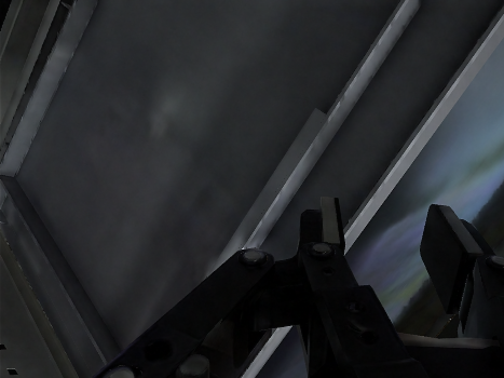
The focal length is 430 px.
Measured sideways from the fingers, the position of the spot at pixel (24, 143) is 28.2cm to the left.
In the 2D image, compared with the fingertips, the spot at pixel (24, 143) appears higher.
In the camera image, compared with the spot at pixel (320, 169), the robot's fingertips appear lower.
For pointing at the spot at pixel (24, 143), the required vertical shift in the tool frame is down.
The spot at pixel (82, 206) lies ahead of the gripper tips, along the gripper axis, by 14.9cm.
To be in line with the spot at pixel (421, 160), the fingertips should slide 3.7cm to the right.
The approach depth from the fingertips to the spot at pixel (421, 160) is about 8.8cm.
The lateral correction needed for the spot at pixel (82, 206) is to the left.
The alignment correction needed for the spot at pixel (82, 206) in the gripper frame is 20.1cm to the left and 6.8cm down.
